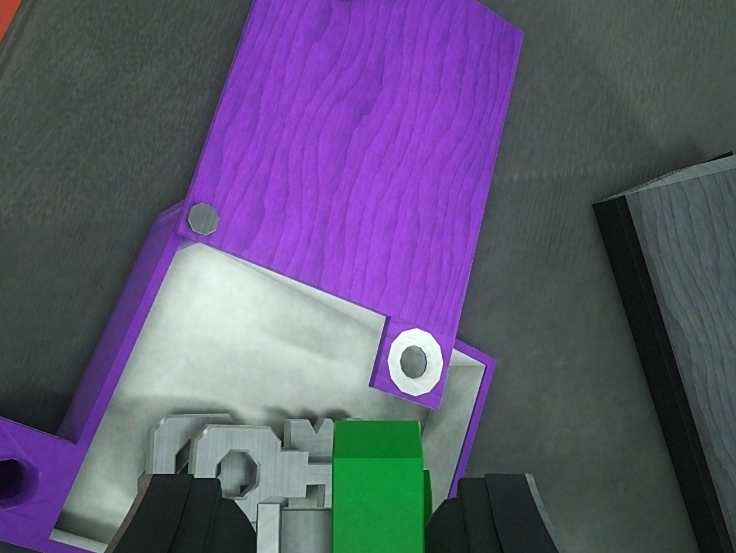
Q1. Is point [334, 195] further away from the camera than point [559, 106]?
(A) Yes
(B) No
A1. B

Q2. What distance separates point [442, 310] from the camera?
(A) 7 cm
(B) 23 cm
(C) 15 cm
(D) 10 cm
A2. B

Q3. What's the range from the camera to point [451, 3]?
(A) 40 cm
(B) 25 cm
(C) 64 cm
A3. B

